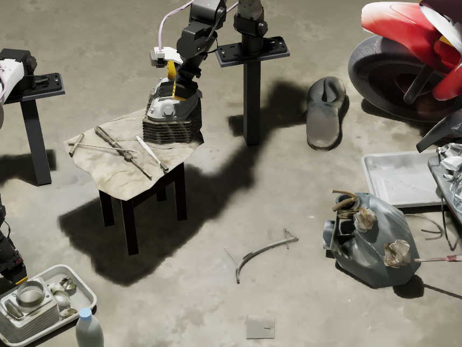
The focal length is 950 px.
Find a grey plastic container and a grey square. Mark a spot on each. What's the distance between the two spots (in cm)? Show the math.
Grey plastic container: at (385, 242), depth ≈ 260.3 cm
Grey square: at (256, 323), depth ≈ 255.0 cm
Difference in the image plane ≈ 41.0 cm
Depth difference = 260.3 - 255.0 = 5.3 cm
Distance = √(difference in the image plane² + depth difference²) = √(41.0² + 5.3²) = 41.3 cm
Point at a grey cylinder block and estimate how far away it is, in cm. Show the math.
Location: (34, 311)
Edges: (4, 324), (52, 293)
Size in the image = √((52 - 4)² + (324 - 293)²) = 57 px
Real size ≈ 14.6 cm
Distance = focal length · real size / size in the image = 950 · 14.6 / 57 = 243.3 cm
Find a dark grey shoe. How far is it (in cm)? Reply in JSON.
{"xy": [326, 103], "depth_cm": 308.3}
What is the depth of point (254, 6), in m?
2.65
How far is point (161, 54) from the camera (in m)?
2.41
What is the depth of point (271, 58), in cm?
280.7
